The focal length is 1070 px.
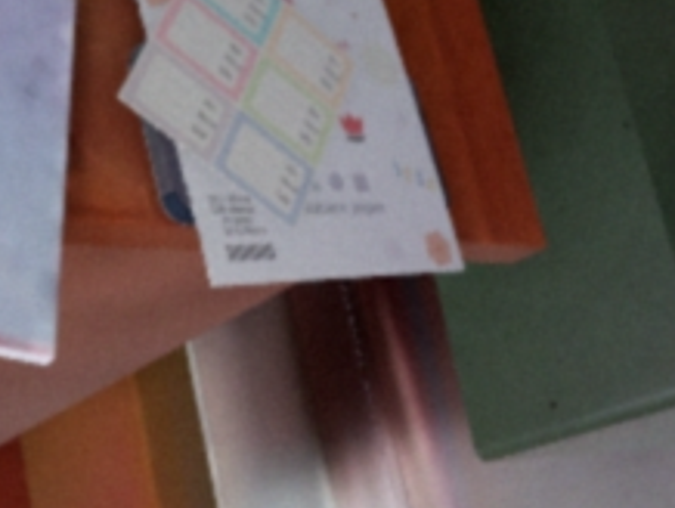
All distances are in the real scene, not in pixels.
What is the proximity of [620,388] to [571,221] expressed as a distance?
0.12m

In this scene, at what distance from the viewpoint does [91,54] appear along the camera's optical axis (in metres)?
0.42

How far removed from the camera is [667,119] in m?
0.72

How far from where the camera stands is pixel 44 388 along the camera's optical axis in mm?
798

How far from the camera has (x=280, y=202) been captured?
0.44 meters

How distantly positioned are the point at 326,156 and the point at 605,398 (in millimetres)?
317

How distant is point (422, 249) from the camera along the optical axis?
0.49m

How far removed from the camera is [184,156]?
1.356 feet

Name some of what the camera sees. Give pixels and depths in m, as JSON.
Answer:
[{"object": "small pastel label sheet", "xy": [252, 97], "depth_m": 0.447}, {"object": "dark rounded slab", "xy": [171, 178], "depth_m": 0.409}, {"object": "white printed card", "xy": [410, 224], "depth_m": 0.488}]

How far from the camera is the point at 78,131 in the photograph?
15.79 inches

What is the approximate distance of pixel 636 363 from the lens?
2.226 feet

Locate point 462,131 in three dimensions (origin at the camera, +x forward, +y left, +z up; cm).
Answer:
(56.2, -6.4, 6.3)

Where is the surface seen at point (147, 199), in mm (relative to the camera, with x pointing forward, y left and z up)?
(411, 74, 21)
